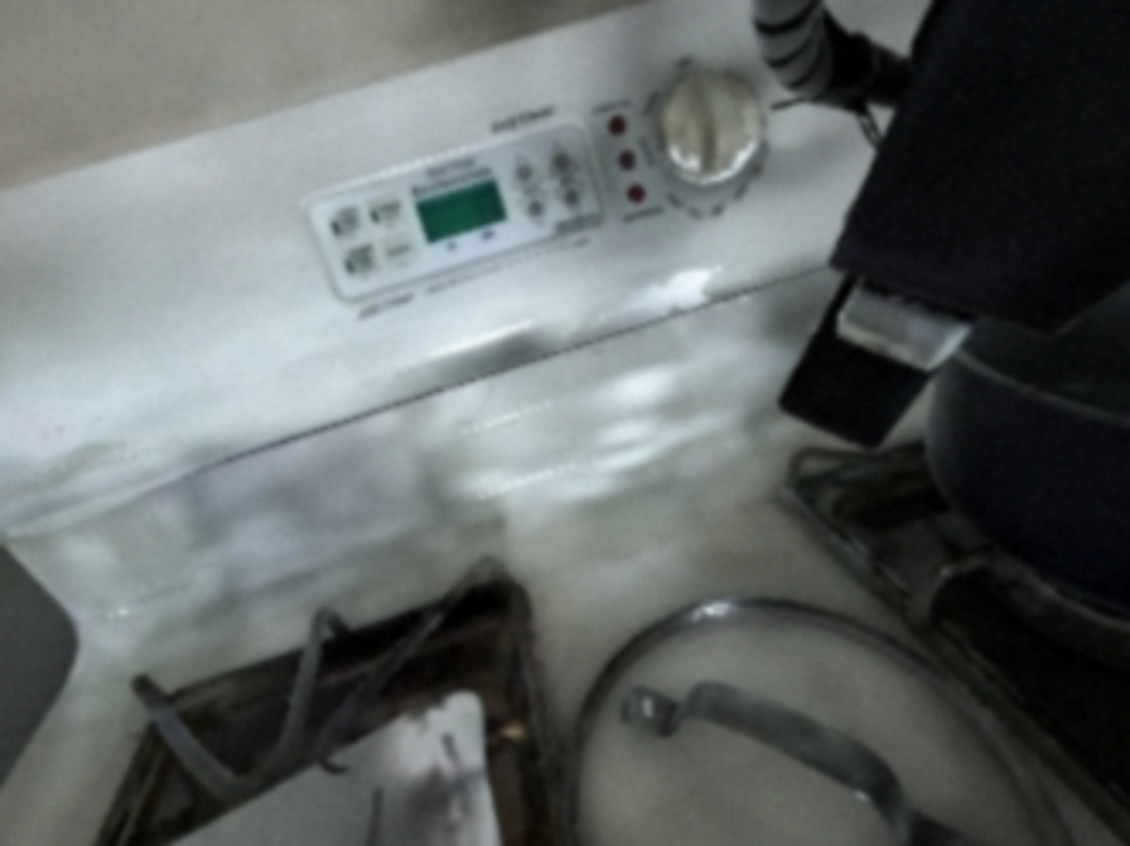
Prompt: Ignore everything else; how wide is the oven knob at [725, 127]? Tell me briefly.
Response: Best guess: 4.9 centimeters.

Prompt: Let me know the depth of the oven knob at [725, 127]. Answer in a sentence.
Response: It's 25.5 centimeters away.

